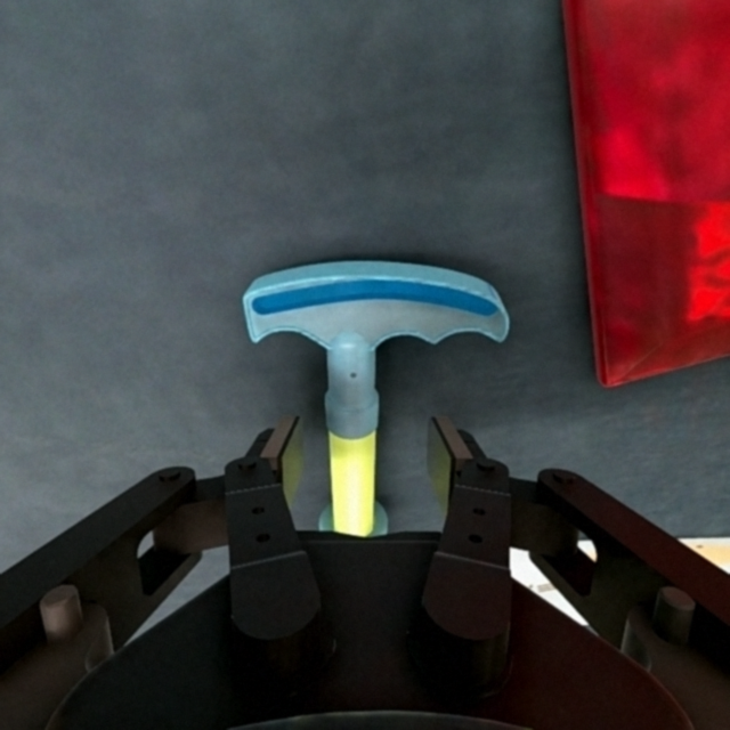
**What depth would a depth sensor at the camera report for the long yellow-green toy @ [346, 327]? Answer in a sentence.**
It's roughly 12 cm from the lens.

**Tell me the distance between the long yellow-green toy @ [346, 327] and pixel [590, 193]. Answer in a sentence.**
I'd say 8 cm.

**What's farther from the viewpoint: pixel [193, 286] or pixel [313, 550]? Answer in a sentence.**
Pixel [193, 286] is farther.

